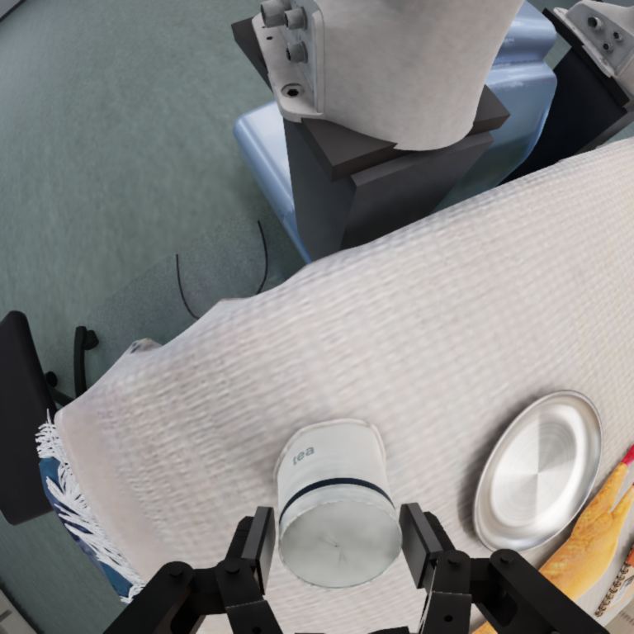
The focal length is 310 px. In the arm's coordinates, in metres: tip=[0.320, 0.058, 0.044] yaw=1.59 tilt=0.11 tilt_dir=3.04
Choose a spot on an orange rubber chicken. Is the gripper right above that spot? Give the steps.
Orange rubber chicken: at (583, 541)
Spot straight below the gripper: (330, 472)
Gap right in the image ≈ 0.220 m
Gap up in the image ≈ -0.097 m
Image right, in the arm's axes = (cos(yaw), sin(yaw)) = (cos(1.59), sin(1.59)) = (-0.019, 1.000)
Image up, in the arm's axes = (-sin(yaw), cos(yaw)) = (-1.000, -0.019)
Move = gap right * image right + gap up * image up = 0.220 * (-0.019, 1.000) + (-0.097) * (-1.000, -0.019) = (0.093, 0.222) m
Goal = tip + move = (0.320, 0.058) + (0.093, 0.222) = (0.413, 0.280) m
Distance to move = sqrt(0.093^2 + 0.222^2) = 0.241 m
Lined up (within 0.02 m)? 0.241 >= 0.02, so no
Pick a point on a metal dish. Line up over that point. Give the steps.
Metal dish: at (560, 464)
Spot straight below the gripper: (330, 472)
Gap right in the image ≈ 0.191 m
Gap up in the image ≈ -0.022 m (measured in the arm's xy plane; from this camera angle, the point appears above the landing spot)
Image right, in the arm's axes = (cos(yaw), sin(yaw)) = (cos(1.59), sin(1.59)) = (-0.019, 1.000)
Image up, in the arm's axes = (-sin(yaw), cos(yaw)) = (-1.000, -0.019)
Move = gap right * image right + gap up * image up = 0.191 * (-0.019, 1.000) + (-0.022) * (-1.000, -0.019) = (0.018, 0.191) m
Goal = tip + move = (0.320, 0.058) + (0.018, 0.191) = (0.338, 0.249) m
Distance to move = sqrt(0.018^2 + 0.191^2) = 0.192 m
Already lined up (within 0.02 m)? 0.192 >= 0.02, so no
